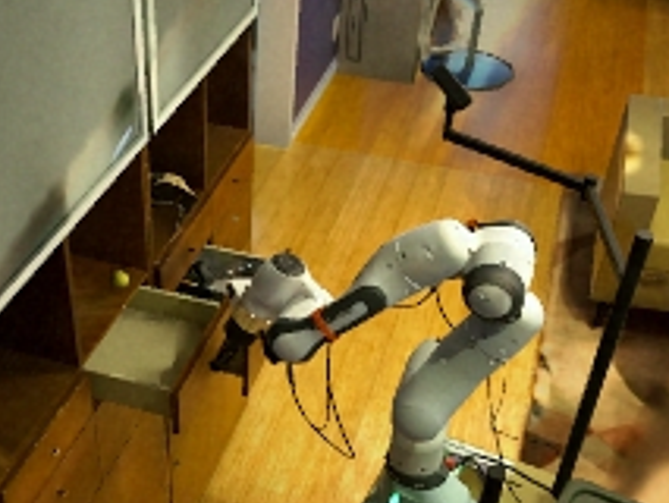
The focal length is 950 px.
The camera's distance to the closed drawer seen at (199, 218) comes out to 2.4 m.
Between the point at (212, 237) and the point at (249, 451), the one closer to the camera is the point at (212, 237).
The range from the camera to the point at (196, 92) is 2.3 m.
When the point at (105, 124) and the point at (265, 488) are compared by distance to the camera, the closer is the point at (105, 124).
